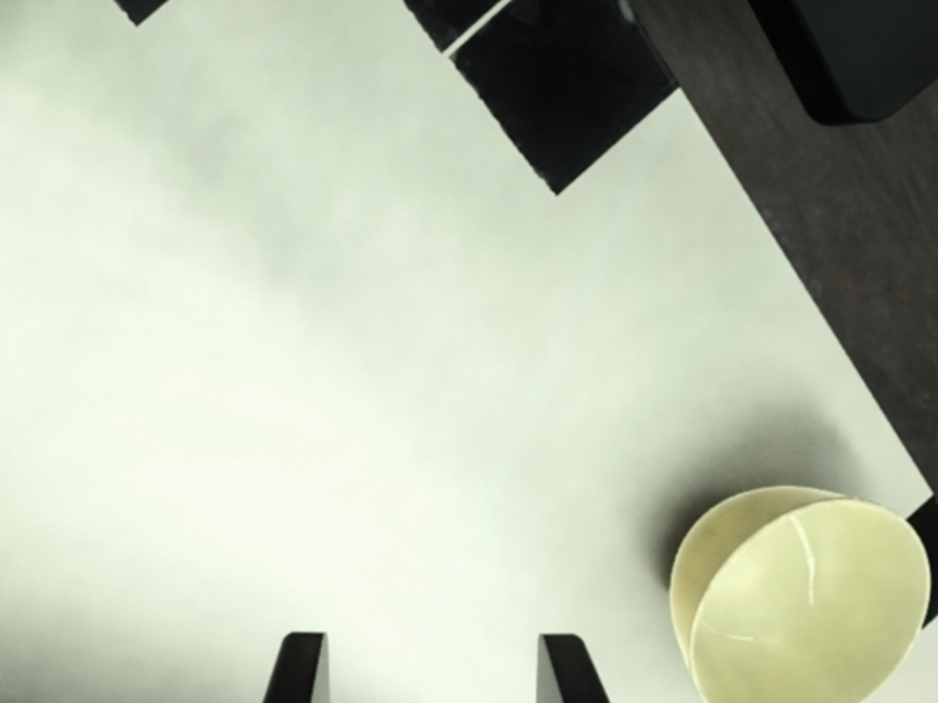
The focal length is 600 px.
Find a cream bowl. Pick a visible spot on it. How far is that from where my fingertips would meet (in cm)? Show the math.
Where the fingertips would meet: pixel (434, 680), depth ~ 9.8 cm
Cream bowl: pixel (790, 584), depth ~ 21.9 cm
Ahead = object depth - fingertip depth = 21.9 - 9.8 = 12.1 cm
Right of the fingertips ~ 13.4 cm
Down from the fingertips ~ 3.9 cm
Distance = sqrt(ahead**2 + right**2 + down**2) = sqrt(12.1**2 + 13.4**2 + 3.9**2) = 18.5 cm
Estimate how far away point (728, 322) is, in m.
0.198
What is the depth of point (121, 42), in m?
0.150
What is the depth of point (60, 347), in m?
0.163
